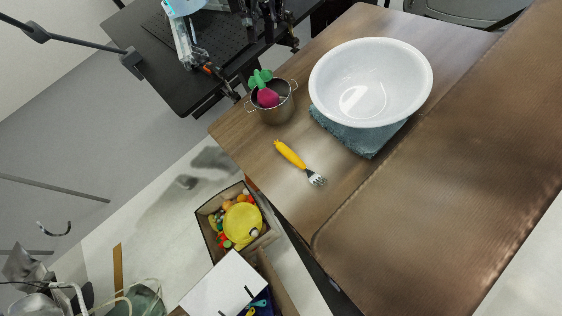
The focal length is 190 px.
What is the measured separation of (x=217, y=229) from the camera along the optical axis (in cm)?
93.9

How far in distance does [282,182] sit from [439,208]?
25.5 cm

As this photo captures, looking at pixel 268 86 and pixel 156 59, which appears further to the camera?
pixel 156 59

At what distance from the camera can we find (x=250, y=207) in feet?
3.024

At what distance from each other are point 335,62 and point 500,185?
0.333 meters

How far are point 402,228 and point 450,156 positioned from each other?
0.106m

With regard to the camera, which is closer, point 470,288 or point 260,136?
point 470,288

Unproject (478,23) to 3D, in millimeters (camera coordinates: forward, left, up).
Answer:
(749, -773, 524)

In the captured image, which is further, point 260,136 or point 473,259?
point 260,136

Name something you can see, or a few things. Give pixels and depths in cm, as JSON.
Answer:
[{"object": "white bowl", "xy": [385, 83], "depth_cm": 40.8}, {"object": "fork", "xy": [292, 155], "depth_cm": 40.3}, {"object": "silver metal pot", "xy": [268, 117], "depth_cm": 43.9}]

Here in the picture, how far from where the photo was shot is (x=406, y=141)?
0.245 meters

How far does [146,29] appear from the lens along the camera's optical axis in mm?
793

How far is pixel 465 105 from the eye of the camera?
24.7 cm

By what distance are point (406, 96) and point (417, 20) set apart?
322 millimetres

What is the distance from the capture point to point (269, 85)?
46.8 centimetres

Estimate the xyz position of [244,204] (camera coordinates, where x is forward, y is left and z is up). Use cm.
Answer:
(92.3, 17.6, -22.3)

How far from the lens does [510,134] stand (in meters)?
0.221

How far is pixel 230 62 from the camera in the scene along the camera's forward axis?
57.1 centimetres
